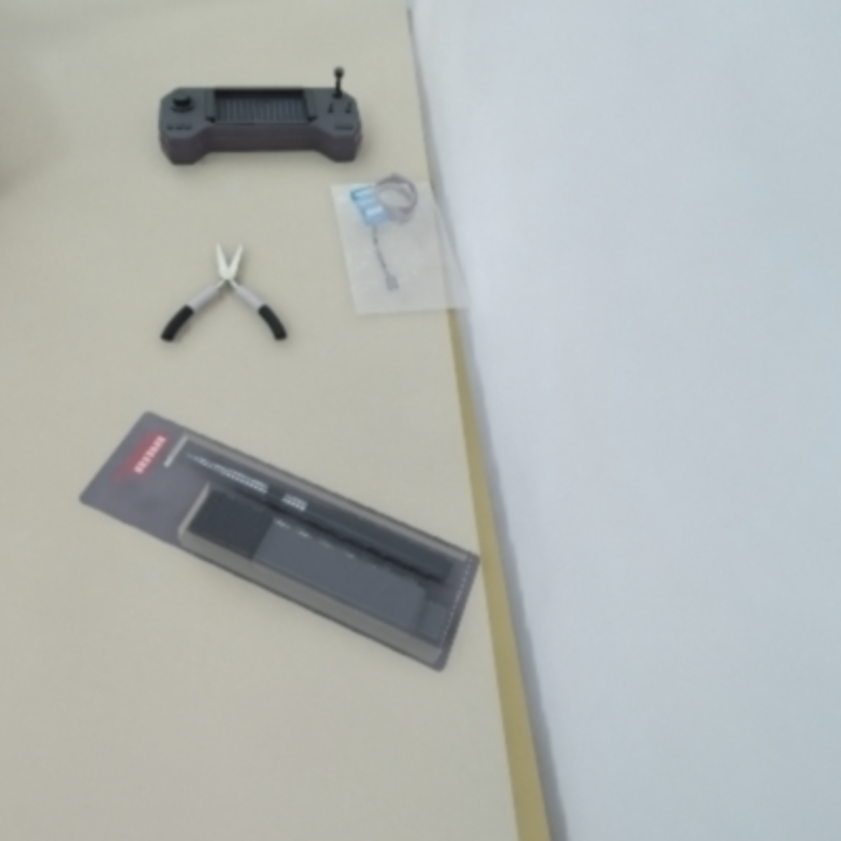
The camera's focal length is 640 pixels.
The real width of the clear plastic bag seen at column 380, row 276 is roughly 11 cm.
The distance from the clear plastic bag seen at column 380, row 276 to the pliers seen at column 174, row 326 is 19 cm.
